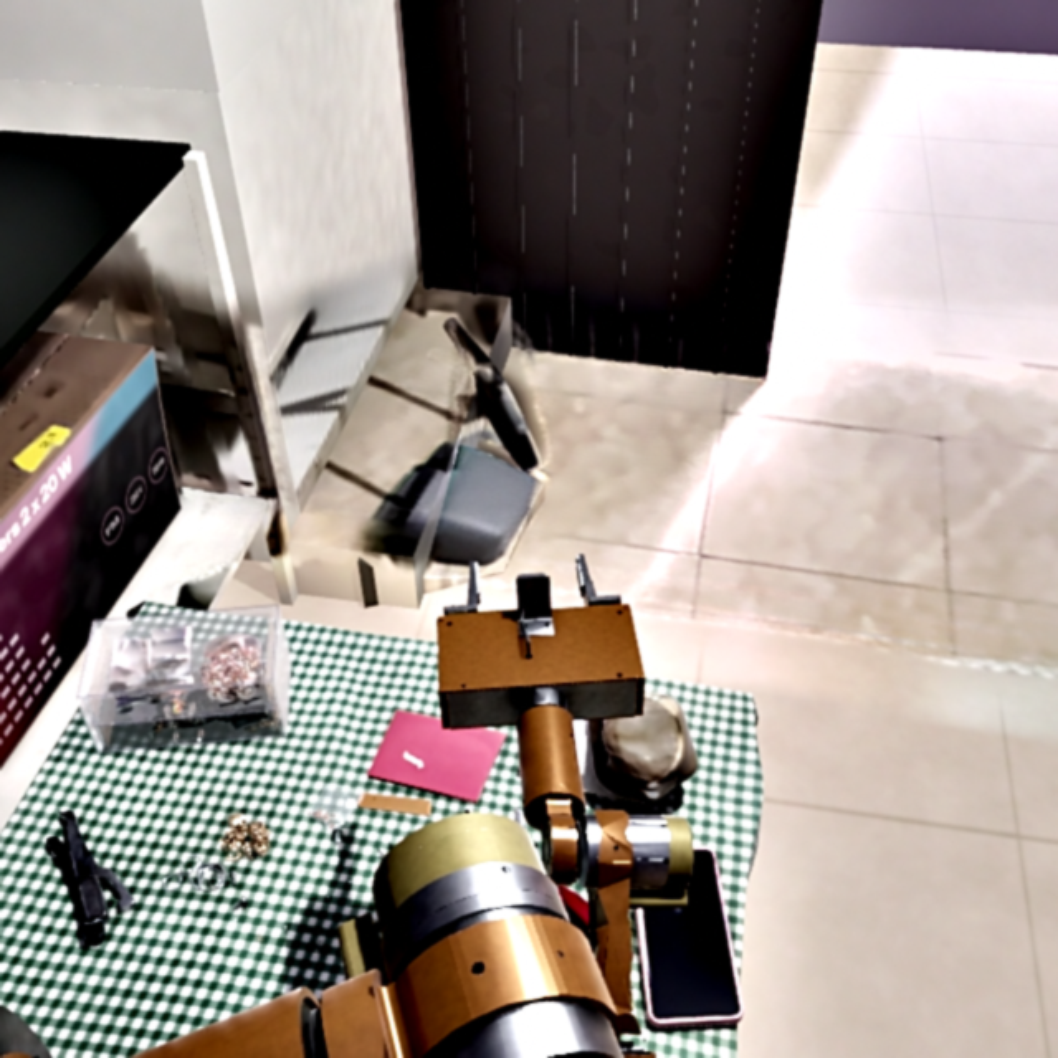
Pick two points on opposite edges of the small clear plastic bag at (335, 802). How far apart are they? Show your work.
Real span ≈ 4.6 cm
Edges: (322, 822), (346, 786)
Span in pixels = √((346 - 322)² + (822 - 786)²) = 43 px
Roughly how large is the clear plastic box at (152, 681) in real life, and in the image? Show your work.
Real span ≈ 21.9 cm
Edges: (77, 688), (290, 670)
Span in pixels = √((290 - 77)² + (688 - 670)²) = 214 px
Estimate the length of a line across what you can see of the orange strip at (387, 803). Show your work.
Real span ≈ 7.4 cm
Edges: (359, 800), (429, 808)
Span in pixels = √((429 - 359)² + (808 - 800)²) = 70 px
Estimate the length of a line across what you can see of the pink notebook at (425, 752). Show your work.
Real span ≈ 12.3 cm
Edges: (382, 742), (492, 768)
Span in pixels = √((492 - 382)² + (768 - 742)²) = 113 px
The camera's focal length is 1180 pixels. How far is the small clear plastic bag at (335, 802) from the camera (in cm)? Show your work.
Distance = focal length × real span / span in pixels = 1180 × 4.6 / 43 = 126.2 cm
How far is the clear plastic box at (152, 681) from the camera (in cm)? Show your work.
Distance = focal length × real span / span in pixels = 1180 × 21.9 / 214 = 120.8 cm
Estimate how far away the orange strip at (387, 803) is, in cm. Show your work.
Distance = focal length × real span / span in pixels = 1180 × 7.4 / 70 = 124.7 cm
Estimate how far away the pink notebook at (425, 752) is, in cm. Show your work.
Distance = focal length × real span / span in pixels = 1180 × 12.3 / 113 = 128.4 cm
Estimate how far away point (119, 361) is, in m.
1.936
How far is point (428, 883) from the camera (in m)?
0.473
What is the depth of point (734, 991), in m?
1.045
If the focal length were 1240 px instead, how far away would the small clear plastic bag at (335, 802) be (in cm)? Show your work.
Distance = focal length × real span / span in pixels = 1240 × 4.6 / 43 = 132.7 cm
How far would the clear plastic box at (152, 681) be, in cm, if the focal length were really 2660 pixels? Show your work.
Distance = focal length × real span / span in pixels = 2660 × 21.9 / 214 = 272.2 cm
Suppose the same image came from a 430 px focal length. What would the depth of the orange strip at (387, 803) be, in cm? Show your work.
Distance = focal length × real span / span in pixels = 430 × 7.4 / 70 = 45.5 cm
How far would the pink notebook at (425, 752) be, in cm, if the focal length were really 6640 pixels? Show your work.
Distance = focal length × real span / span in pixels = 6640 × 12.3 / 113 = 722.8 cm
